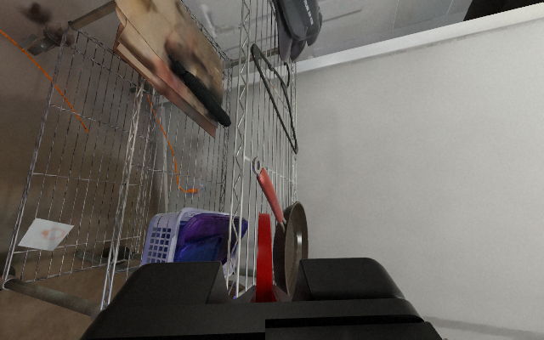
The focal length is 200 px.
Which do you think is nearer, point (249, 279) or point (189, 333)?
point (189, 333)

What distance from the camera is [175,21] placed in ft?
2.017

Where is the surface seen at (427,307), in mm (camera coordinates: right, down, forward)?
(628, 553, 808)

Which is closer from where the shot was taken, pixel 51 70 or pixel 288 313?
pixel 288 313

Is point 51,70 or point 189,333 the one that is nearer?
point 189,333

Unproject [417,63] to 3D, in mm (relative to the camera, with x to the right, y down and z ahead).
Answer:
(607, -444, 836)

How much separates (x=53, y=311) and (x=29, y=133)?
72.6 cm

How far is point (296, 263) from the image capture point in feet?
2.046

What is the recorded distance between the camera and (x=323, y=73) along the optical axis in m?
0.968

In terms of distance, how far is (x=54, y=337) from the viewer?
82.3 centimetres

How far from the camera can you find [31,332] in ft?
2.505

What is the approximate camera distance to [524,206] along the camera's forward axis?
717mm

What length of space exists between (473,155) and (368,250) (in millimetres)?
548

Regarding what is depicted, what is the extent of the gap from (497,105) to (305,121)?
71.7 cm

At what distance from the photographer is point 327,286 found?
0.041 metres

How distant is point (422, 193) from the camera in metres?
0.823

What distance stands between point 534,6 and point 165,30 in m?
1.250
